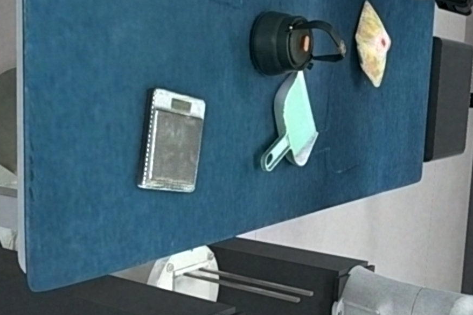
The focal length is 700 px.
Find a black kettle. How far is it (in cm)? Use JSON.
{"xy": [277, 49], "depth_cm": 99.0}
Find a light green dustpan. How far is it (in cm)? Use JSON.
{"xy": [293, 121], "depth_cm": 114.0}
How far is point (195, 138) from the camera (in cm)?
90.8
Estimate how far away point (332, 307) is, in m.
1.375
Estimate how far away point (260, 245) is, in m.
1.571
